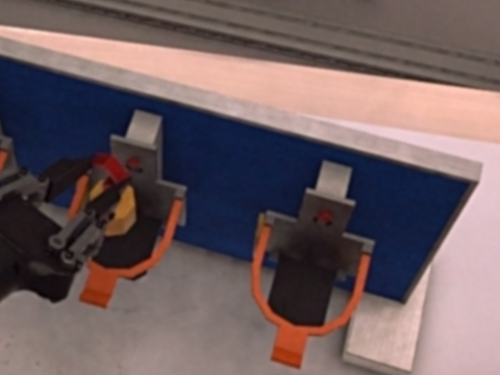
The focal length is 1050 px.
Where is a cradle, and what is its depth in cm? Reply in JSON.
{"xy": [309, 238], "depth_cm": 82.9}
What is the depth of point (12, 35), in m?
1.201
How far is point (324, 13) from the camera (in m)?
1.944
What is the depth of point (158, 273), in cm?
102.6
